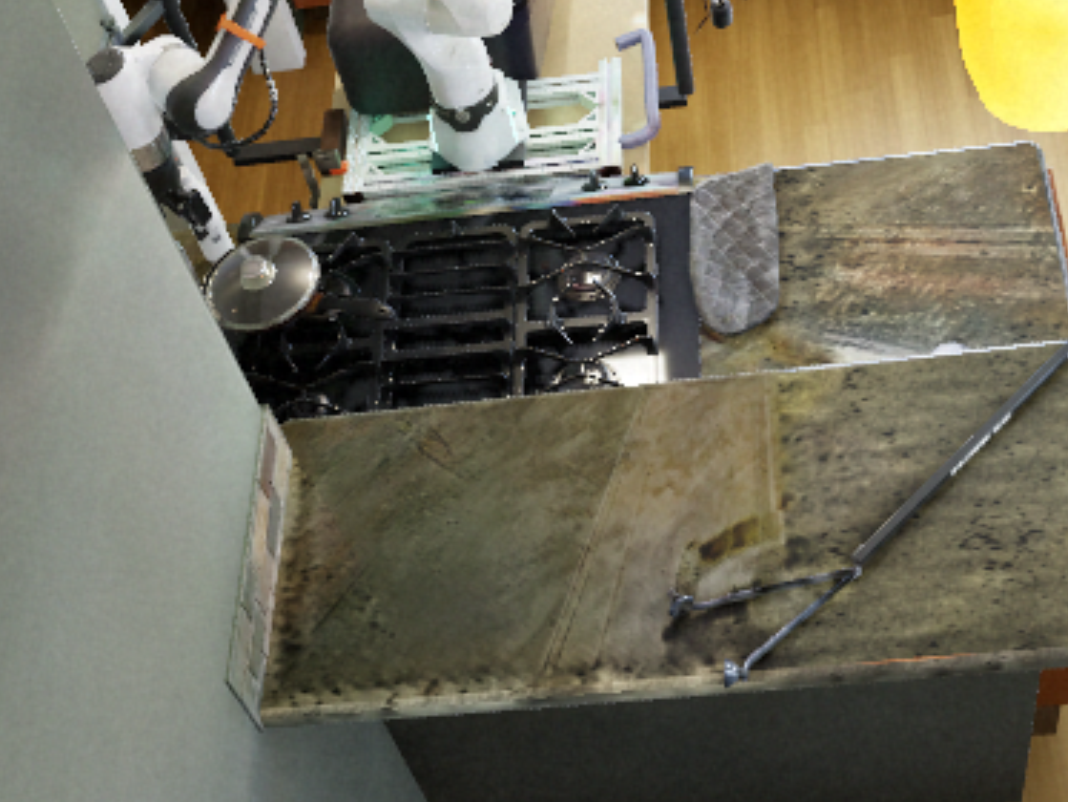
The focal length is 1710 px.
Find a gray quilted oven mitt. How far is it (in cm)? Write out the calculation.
Position in the image: (743, 244)
Endpoints: (690, 250), (778, 250)
Size in the image = 778 - 690 = 88 px
Actual size ≈ 14.2 cm
Distance = focal length · actual size / size in the image = 1710 · 14.2 / 88 = 275.9 cm
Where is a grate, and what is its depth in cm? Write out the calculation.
Position in the image: (568, 224)
Endpoints: (516, 300), (654, 300)
Size in the image = 654 - 516 = 138 px
Actual size ≈ 22.5 cm
Distance = focal length · actual size / size in the image = 1710 · 22.5 / 138 = 278.8 cm
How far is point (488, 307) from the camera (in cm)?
279.9
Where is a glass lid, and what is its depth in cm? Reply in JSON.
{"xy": [250, 299], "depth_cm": 275.8}
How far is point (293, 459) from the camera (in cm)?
247.4
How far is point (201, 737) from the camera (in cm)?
204.5
